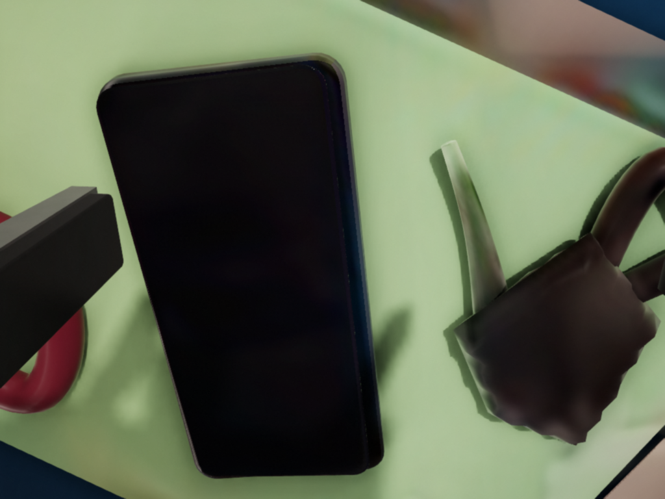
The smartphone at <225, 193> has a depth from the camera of 17.1 cm.
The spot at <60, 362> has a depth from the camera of 19.7 cm.
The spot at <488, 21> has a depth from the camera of 15.7 cm.
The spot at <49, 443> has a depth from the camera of 23.1 cm.
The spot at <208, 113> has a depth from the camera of 16.1 cm.
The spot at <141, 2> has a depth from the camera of 15.8 cm.
